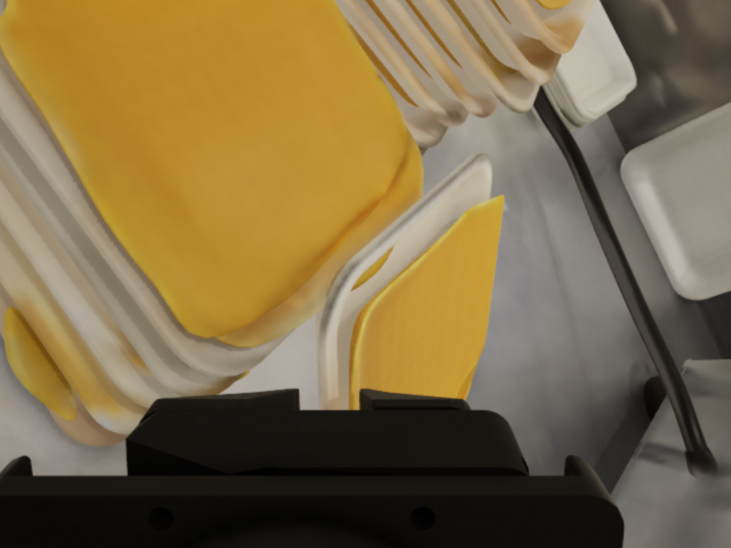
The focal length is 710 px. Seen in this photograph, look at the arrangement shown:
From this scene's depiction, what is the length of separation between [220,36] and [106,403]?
11.7 centimetres

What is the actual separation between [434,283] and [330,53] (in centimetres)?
9.8

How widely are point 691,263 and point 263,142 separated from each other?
0.49 m

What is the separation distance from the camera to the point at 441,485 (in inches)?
4.32

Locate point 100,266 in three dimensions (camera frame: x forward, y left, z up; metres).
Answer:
(0.181, 0.068, 0.002)

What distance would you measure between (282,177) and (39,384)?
0.09m

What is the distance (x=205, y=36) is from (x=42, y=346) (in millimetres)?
105

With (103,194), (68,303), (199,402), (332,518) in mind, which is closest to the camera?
(332,518)

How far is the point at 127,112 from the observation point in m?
0.19

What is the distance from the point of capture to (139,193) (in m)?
0.18

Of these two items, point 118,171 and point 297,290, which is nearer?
point 118,171

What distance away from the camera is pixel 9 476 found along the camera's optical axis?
113 mm

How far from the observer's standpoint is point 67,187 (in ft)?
0.54

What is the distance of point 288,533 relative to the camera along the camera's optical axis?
4.12 inches

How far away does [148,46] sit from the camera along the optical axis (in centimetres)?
20.3

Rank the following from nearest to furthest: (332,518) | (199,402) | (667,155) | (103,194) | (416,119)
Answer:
1. (332,518)
2. (199,402)
3. (103,194)
4. (416,119)
5. (667,155)

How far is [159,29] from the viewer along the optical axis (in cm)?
20.7

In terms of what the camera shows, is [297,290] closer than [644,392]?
Yes

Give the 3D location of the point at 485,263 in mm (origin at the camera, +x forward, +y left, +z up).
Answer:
(312, -53, 4)

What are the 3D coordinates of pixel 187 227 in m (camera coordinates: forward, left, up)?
(0.189, 0.048, 0.013)

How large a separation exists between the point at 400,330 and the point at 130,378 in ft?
0.36

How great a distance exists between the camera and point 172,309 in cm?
16.9

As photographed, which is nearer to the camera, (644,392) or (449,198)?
(449,198)
